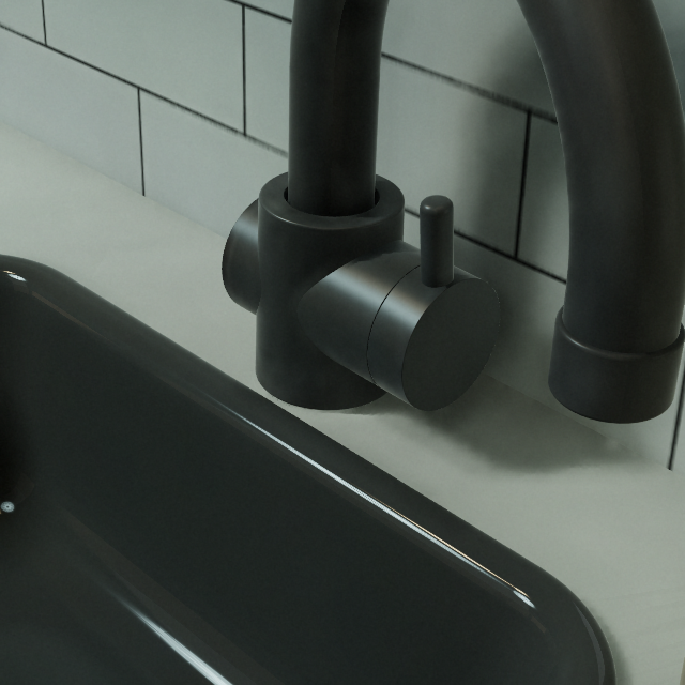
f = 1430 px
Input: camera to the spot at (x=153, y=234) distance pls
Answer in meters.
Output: About 0.421 m.
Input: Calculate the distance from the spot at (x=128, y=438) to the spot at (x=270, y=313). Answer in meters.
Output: Somewhere around 0.056 m.
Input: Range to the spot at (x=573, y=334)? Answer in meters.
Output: That's 0.231 m.
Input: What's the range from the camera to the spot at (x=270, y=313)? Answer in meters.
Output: About 0.335 m.
